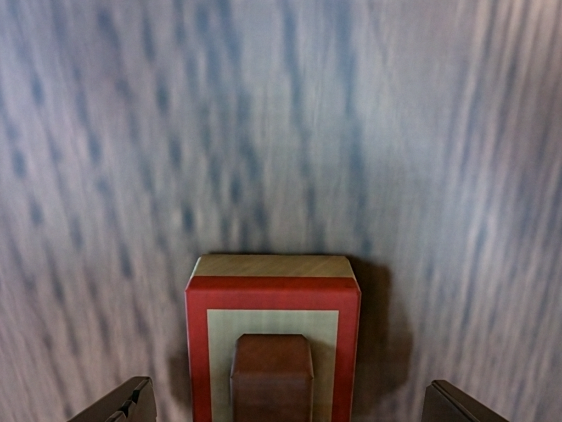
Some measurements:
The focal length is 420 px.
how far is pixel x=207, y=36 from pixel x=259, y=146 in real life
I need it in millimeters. 22 millimeters
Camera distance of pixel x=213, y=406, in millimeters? 82 millimeters
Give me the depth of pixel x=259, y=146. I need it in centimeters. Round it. 8 centimeters
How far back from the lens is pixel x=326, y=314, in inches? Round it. 3 inches
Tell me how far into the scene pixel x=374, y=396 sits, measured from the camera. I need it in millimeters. 102 millimeters
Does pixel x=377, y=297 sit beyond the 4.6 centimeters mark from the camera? yes
